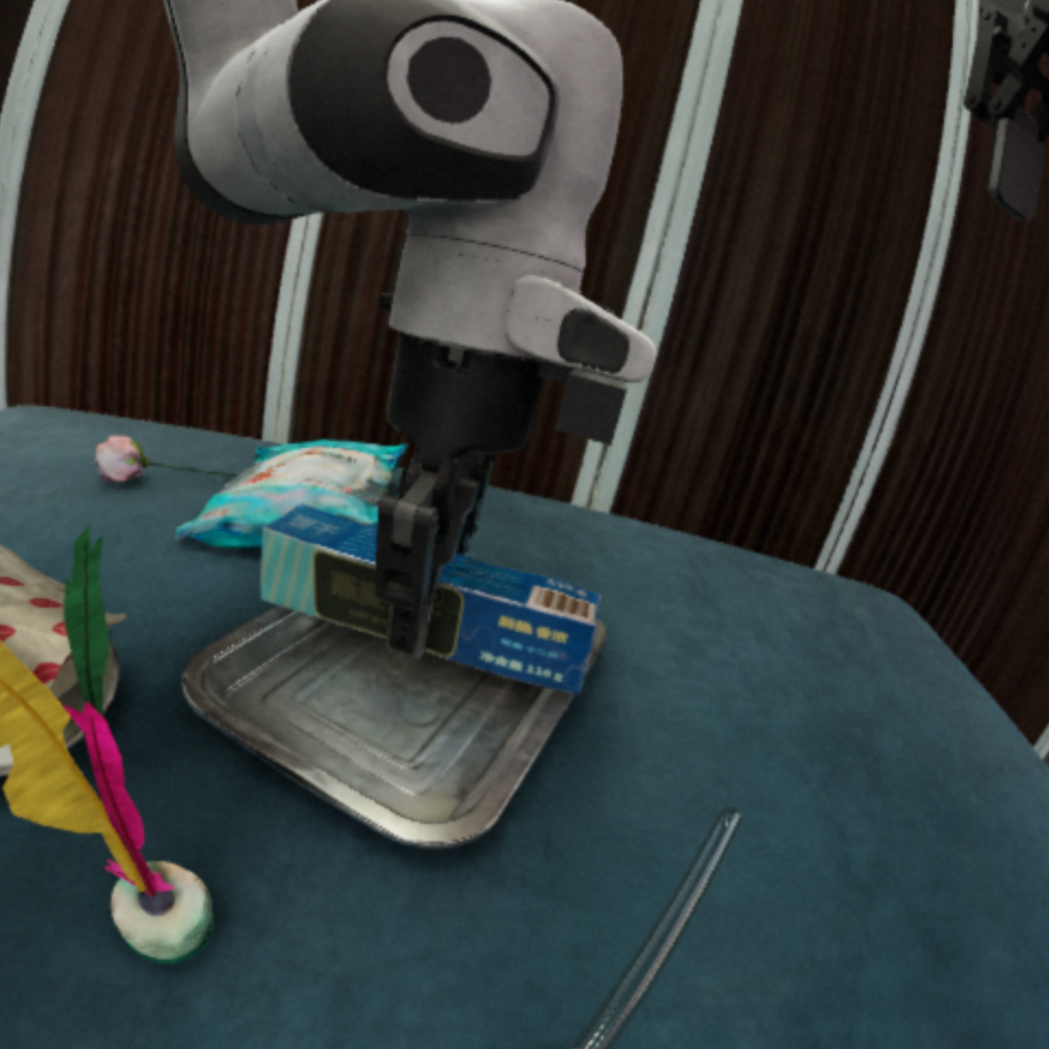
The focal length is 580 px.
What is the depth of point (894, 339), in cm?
67.8
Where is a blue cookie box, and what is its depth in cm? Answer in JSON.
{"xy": [551, 645], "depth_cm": 31.4}
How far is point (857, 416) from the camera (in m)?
0.735
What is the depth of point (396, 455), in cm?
58.5
